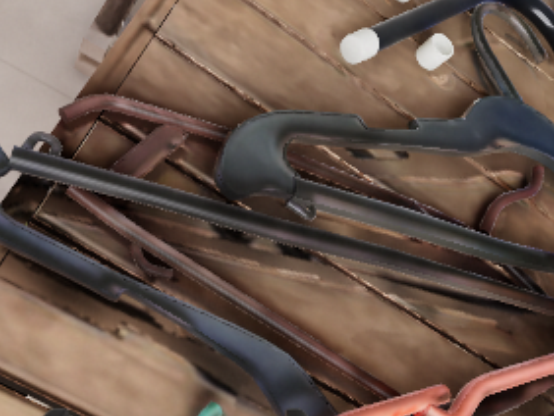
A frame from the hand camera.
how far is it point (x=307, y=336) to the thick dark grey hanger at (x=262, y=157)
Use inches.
2.8 inches

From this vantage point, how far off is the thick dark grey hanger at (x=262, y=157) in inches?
9.2 inches

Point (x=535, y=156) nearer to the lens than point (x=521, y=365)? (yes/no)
no

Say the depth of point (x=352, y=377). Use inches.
9.3 inches

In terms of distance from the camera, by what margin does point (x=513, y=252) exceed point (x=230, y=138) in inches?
2.4 inches

